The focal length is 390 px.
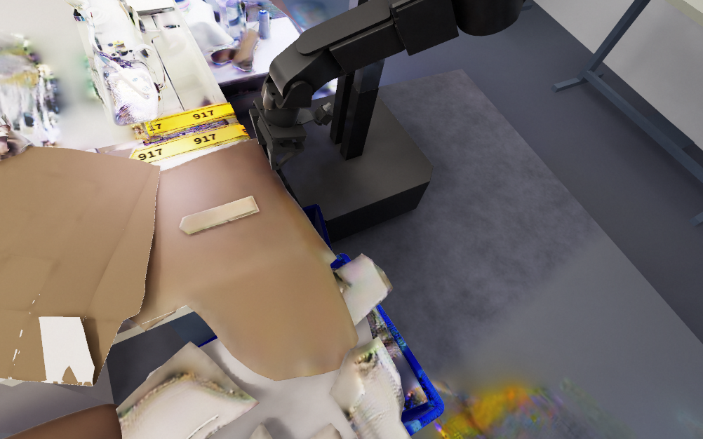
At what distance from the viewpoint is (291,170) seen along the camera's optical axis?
1.548 m

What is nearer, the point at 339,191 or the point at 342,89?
the point at 342,89

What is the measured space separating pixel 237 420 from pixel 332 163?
40.55 inches

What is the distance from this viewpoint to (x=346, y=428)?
2.913ft

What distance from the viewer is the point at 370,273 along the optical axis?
0.940 meters

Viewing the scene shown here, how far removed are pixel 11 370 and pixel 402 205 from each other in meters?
1.348

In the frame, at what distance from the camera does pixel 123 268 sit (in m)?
0.715

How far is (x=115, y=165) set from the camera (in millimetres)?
835

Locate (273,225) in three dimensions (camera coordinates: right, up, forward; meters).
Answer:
(-0.168, -0.013, 0.839)

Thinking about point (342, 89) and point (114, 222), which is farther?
point (342, 89)

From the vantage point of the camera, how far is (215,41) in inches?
52.54

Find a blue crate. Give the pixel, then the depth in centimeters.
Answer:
[422,414], 105.3 centimeters

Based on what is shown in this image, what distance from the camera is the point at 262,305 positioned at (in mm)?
770

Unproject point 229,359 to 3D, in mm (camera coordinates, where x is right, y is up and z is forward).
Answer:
(-253, -289, 807)

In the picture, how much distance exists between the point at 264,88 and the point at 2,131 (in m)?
0.576

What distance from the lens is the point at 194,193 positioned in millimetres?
853

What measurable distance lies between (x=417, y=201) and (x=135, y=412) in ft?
4.264

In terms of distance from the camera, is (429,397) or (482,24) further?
(429,397)

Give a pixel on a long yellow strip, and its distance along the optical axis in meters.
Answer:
(208, 139), 0.943 meters
